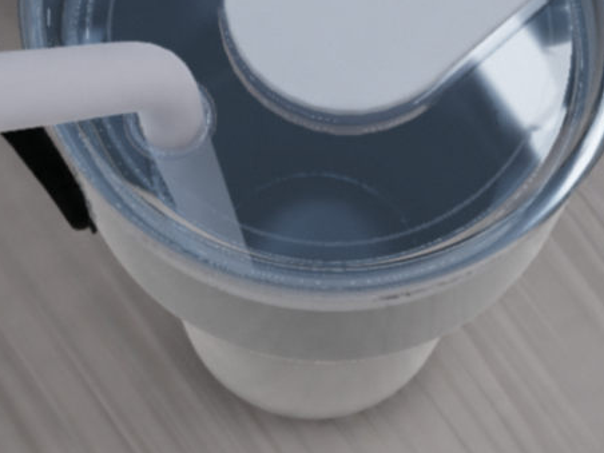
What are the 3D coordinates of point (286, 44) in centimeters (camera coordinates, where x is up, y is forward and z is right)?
(3.0, 24.6, -0.2)

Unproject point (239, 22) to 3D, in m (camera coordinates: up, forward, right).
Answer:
(0.033, 0.247, -0.010)

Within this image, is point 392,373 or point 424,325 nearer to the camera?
point 424,325

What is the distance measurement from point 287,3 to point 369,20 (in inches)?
0.54

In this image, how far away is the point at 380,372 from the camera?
0.363 m

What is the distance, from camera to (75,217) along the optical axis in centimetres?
32.8

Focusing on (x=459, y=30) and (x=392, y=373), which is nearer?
(x=459, y=30)

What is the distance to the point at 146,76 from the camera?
0.728ft

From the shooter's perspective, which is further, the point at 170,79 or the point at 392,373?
the point at 392,373

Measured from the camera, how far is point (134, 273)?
0.923ft

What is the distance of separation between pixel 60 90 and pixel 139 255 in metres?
0.058

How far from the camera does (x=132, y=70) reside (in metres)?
0.220

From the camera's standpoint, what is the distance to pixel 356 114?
0.804 ft

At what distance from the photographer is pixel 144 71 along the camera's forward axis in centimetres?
22.2

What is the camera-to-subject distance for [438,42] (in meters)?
0.246
